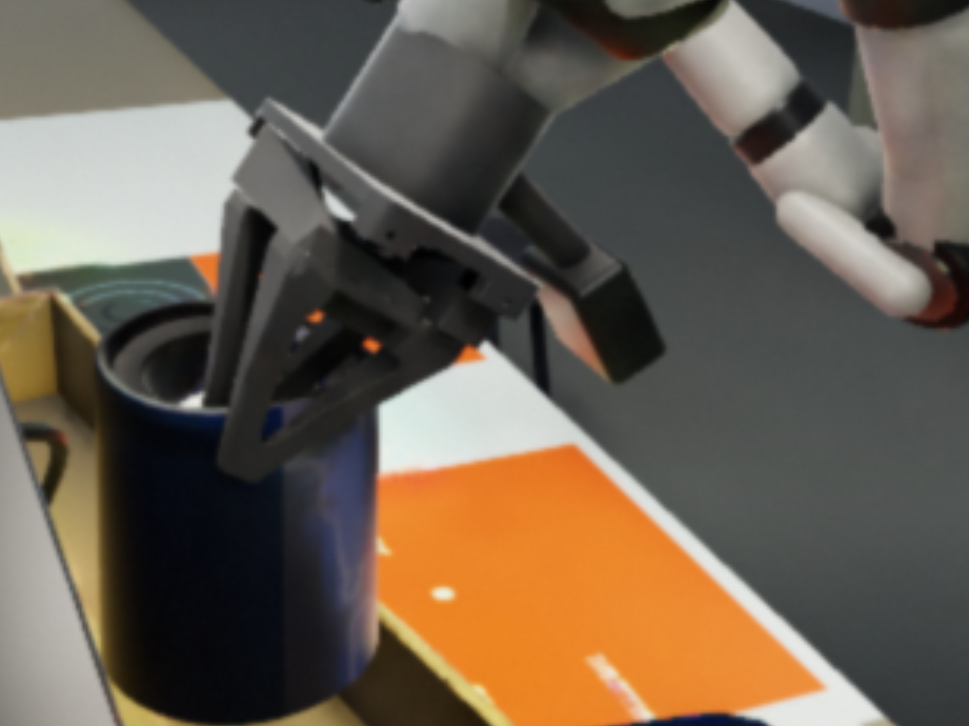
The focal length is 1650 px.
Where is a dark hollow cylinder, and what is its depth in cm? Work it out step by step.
Pixel: (222, 547)
Opposite edges: (98, 511), (377, 511)
Size in the image = 377 - 98 = 279 px
Actual size ≈ 9.2 cm
Distance from the camera = focal length * actual size / size in the image = 1650 * 9.2 / 279 = 54.4 cm
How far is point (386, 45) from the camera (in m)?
0.491
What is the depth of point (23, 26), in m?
2.372
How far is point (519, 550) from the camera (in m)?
1.072
